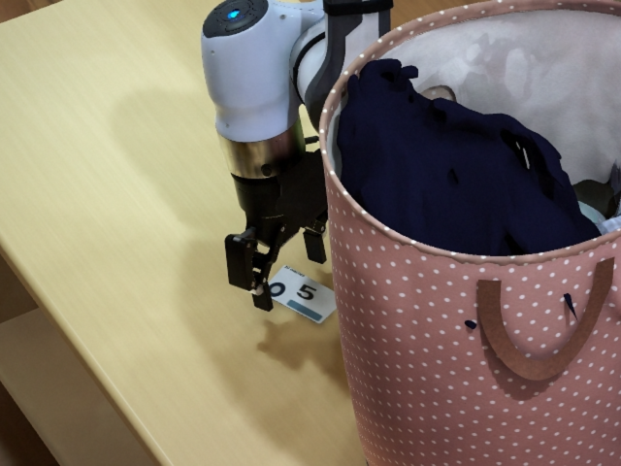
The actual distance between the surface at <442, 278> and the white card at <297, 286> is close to 0.61 metres.
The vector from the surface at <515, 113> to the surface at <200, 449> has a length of 0.48 metres.
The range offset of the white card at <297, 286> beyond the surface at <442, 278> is 0.60 metres.
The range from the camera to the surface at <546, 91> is 2.50 metres.
